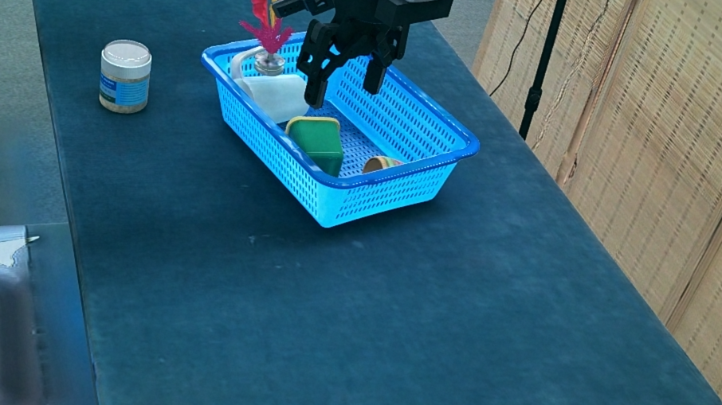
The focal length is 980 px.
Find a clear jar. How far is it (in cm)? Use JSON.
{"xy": [115, 98], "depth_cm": 136.8}
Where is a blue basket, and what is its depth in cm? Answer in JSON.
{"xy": [336, 200], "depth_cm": 123.0}
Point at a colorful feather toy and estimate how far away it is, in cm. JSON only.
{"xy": [262, 66], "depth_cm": 131.4}
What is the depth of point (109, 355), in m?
1.023
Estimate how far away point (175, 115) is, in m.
1.414
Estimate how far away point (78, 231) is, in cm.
116.7
